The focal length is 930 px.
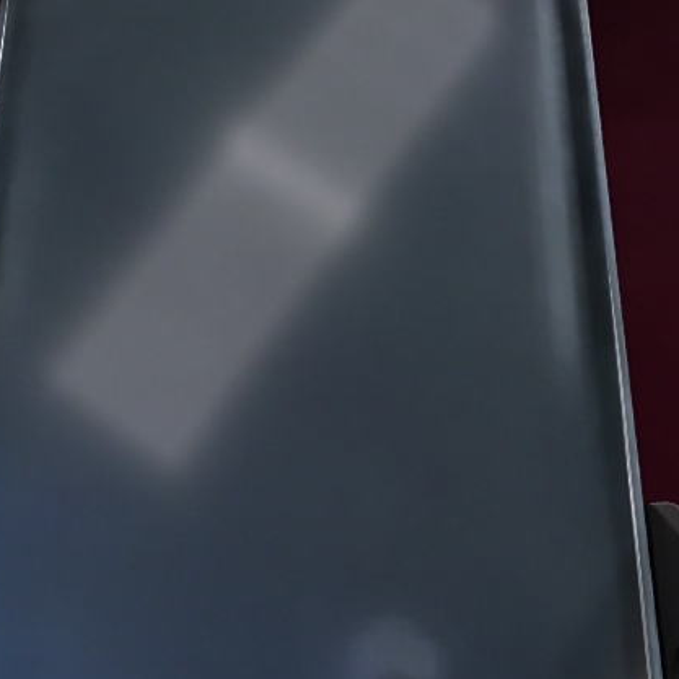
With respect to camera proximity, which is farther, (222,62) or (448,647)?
(222,62)

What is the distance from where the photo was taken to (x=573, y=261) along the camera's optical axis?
105 mm

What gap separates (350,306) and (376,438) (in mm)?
15

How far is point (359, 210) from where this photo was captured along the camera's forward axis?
10.7cm

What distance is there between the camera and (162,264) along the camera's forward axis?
0.10 meters

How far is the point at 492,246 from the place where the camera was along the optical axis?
106 mm

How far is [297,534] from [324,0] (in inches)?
2.63

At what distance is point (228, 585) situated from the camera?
9.3cm

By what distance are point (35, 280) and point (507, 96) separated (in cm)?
6.0

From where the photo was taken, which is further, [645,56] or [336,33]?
[645,56]

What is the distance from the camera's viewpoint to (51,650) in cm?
9.1

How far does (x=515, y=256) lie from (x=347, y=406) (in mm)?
26

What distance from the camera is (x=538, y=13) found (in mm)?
117

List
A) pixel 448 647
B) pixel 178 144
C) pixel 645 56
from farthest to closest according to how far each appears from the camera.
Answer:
pixel 645 56, pixel 178 144, pixel 448 647

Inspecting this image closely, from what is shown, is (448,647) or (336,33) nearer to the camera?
(448,647)

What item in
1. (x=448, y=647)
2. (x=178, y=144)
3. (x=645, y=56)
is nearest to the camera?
(x=448, y=647)

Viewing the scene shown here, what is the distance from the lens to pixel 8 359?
102 mm

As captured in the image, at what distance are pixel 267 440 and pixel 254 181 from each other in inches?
1.23

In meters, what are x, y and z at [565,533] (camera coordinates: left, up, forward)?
(-0.023, -0.020, 0.094)

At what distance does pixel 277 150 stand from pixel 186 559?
48 mm

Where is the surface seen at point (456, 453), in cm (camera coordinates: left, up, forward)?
(-1.2, -1.2, 9.7)

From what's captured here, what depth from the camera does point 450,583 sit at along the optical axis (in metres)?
0.09

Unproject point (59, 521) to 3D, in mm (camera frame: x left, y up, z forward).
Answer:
(29, -19, 95)
